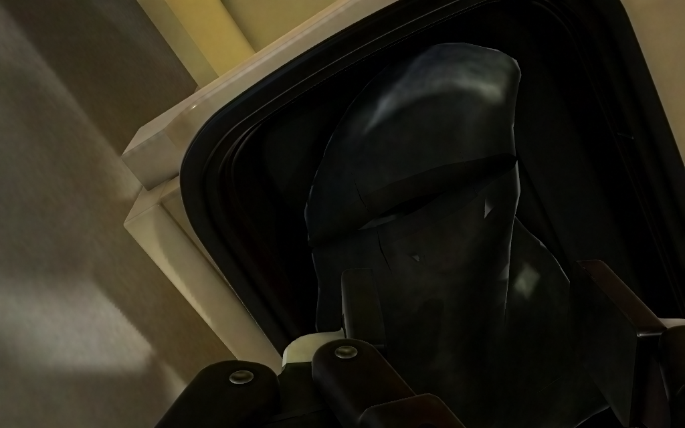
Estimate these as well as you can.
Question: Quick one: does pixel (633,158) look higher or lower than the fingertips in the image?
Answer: higher

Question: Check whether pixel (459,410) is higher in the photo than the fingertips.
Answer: no

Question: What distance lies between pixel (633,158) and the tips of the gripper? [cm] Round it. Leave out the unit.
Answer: 10

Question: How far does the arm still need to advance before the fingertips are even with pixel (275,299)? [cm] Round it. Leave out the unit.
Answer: 7

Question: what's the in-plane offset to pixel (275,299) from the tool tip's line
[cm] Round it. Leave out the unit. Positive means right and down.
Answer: (-5, +4)

